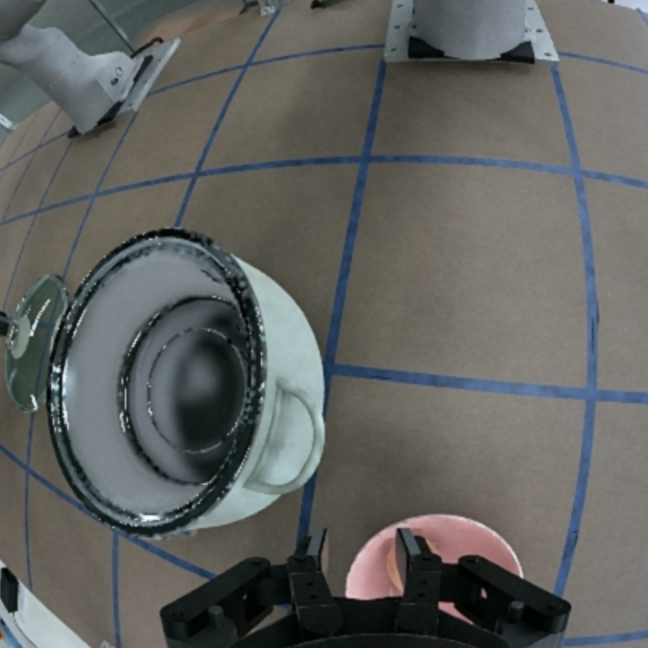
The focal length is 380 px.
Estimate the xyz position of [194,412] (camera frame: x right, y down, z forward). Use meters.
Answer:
(-0.120, 0.080, 0.325)

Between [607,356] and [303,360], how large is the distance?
10.55 inches

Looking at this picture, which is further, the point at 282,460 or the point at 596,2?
the point at 596,2

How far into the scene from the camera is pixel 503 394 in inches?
11.53

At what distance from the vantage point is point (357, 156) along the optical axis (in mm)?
406

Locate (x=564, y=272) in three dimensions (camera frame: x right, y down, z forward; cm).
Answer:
(22.4, -5.0, 30.1)

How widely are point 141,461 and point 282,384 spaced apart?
20.2 cm

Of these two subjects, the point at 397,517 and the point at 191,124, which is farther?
the point at 191,124

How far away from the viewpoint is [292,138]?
0.45 meters

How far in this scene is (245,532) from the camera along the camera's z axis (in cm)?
32.8

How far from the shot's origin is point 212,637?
87 mm

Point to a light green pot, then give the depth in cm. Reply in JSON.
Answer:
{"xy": [148, 343], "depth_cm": 36.2}

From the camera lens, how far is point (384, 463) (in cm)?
30.8

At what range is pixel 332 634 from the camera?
0.252 feet

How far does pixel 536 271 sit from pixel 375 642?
338 millimetres

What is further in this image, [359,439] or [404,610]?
[359,439]

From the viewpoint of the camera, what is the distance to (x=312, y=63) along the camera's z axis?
19.17 inches

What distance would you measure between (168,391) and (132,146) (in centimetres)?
48.8

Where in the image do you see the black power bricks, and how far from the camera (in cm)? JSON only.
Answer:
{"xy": [5, 573], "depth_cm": 50.0}
